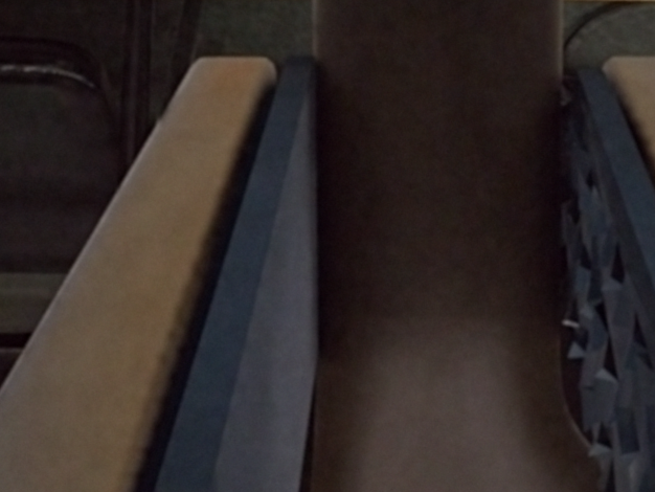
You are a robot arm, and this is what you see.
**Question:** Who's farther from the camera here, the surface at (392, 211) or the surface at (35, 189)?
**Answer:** surface at (35, 189)

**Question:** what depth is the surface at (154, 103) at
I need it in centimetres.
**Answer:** 184

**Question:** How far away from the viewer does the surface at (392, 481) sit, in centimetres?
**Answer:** 9

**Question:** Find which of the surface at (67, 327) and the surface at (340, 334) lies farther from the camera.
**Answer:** surface at (340, 334)

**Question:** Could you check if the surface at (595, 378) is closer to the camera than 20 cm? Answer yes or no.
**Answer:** yes

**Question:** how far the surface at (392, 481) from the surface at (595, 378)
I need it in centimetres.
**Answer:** 2

